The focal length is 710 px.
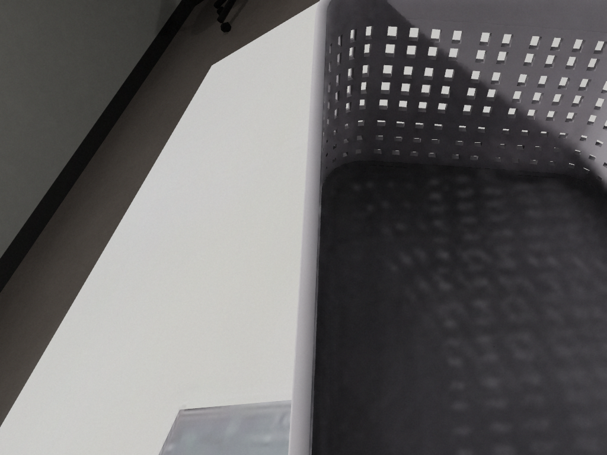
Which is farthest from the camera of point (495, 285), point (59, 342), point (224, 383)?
point (59, 342)

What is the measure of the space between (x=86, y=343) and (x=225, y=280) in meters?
0.17

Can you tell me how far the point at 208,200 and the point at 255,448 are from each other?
0.956 feet

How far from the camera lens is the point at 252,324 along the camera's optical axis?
1.446 feet

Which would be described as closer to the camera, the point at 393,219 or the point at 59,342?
the point at 393,219

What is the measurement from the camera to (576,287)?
170mm

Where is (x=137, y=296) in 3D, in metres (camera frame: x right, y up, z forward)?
(-0.137, -0.057, 0.585)

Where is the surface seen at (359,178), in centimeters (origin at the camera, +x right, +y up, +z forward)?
(1.5, 1.3, 19.2)

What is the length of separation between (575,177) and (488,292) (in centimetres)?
5.0

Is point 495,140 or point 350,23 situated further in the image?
point 495,140

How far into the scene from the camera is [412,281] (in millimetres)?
169

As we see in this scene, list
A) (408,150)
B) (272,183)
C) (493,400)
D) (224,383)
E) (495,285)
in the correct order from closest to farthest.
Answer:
(493,400)
(495,285)
(408,150)
(224,383)
(272,183)

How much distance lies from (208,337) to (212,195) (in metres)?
0.18

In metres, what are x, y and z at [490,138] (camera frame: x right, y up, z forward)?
(0.050, 0.024, 0.188)

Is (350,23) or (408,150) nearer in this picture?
(350,23)

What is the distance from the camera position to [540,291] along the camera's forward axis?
0.554 ft

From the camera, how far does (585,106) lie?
18.0cm

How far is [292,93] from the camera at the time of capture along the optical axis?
64.2cm

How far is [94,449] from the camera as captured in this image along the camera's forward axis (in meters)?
0.47

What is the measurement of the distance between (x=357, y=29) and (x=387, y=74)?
1.6 cm

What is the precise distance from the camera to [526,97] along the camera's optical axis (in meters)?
0.18

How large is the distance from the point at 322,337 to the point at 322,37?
0.211 ft

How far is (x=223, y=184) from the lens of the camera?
61.5 cm
